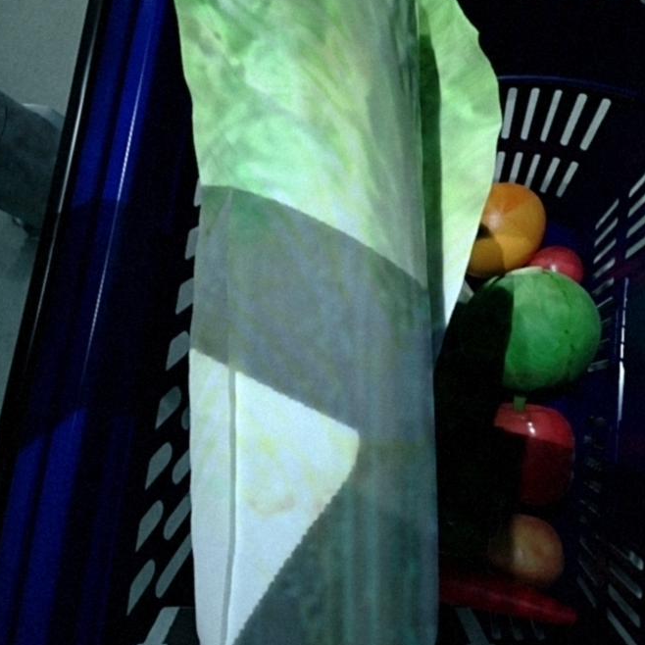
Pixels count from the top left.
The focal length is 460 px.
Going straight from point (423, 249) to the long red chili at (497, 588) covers 12 in.
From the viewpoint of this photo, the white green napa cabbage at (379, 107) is 5 in away.
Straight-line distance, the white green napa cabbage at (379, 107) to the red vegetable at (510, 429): 12 in.
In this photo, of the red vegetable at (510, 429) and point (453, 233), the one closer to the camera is point (453, 233).
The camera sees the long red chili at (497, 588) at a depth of 13 in.
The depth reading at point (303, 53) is 5 in.
